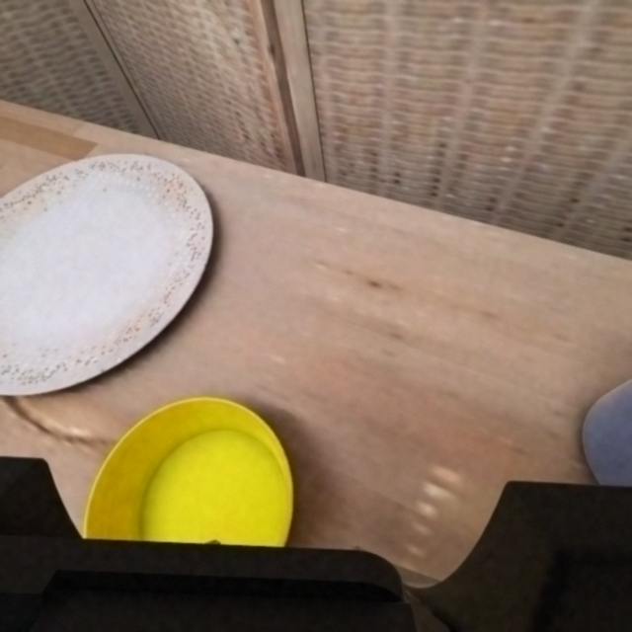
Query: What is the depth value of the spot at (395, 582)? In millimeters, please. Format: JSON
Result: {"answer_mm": 34}
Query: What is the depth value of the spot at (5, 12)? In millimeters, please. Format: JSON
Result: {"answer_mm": 537}
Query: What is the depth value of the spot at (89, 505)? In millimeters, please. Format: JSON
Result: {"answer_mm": 215}
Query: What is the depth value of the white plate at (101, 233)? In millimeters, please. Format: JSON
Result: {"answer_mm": 374}
